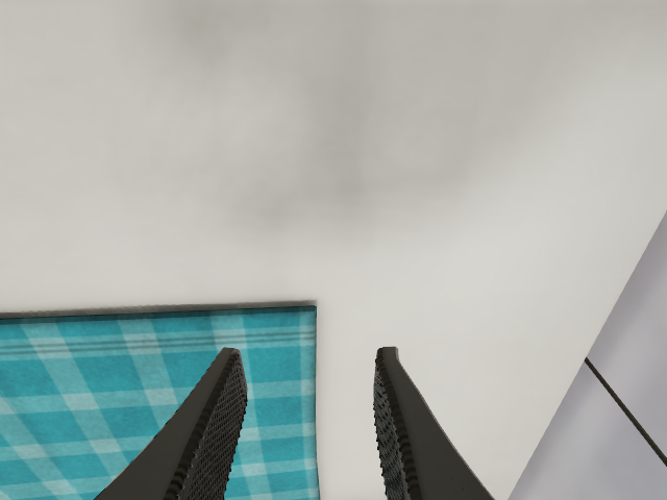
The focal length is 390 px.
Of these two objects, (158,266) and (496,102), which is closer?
(496,102)

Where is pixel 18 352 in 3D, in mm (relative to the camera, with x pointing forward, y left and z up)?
(175, 143, -47)

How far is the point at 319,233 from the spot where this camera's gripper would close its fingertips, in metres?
0.058

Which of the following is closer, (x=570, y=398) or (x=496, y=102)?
(x=496, y=102)

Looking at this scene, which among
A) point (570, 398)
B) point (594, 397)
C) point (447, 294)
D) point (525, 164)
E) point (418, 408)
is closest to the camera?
point (418, 408)

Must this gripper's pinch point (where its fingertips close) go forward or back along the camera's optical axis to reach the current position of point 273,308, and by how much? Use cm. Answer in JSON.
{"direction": "forward", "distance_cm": 5.3}

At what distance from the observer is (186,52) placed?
0.119m

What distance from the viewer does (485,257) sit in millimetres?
177

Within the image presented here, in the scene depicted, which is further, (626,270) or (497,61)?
(626,270)

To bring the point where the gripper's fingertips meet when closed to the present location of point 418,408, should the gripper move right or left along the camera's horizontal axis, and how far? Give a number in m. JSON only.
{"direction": "right", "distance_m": 0.028}

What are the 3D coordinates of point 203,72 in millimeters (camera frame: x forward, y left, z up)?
(123, 41, 57)

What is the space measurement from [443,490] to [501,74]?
0.126 meters

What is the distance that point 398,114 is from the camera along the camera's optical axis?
0.447 ft

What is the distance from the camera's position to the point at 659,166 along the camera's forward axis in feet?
0.519

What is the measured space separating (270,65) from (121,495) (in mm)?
119

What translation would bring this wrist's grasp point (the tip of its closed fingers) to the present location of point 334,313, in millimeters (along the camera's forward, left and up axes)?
(62, -8, 8)

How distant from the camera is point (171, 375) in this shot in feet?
0.633

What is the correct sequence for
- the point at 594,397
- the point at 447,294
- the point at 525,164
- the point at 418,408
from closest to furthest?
the point at 418,408 → the point at 525,164 → the point at 447,294 → the point at 594,397

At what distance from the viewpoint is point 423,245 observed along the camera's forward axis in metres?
0.169

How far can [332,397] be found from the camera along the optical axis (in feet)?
0.736

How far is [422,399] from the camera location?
96mm

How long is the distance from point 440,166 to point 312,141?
50 millimetres

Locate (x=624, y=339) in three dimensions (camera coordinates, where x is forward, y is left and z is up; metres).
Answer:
(0.222, -0.168, -0.051)

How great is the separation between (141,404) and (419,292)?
15.6 cm

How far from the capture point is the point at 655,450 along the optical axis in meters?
0.208

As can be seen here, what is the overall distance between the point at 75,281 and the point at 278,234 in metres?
0.088

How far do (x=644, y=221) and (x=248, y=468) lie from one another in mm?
260
